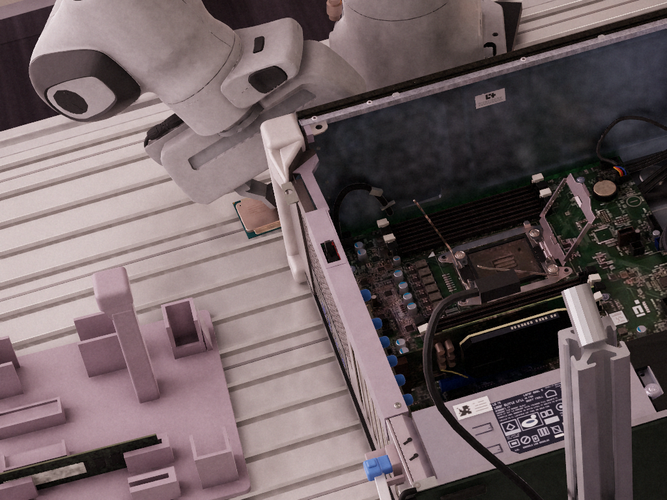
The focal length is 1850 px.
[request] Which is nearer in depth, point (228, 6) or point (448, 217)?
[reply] point (448, 217)
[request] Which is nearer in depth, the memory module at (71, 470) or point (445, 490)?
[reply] point (445, 490)
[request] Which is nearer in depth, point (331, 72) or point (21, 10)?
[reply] point (331, 72)
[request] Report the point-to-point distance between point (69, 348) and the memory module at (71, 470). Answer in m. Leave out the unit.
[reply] 0.15
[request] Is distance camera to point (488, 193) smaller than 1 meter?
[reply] nope
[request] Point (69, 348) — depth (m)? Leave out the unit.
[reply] 1.64
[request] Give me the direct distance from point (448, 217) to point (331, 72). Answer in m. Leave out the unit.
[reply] 0.17
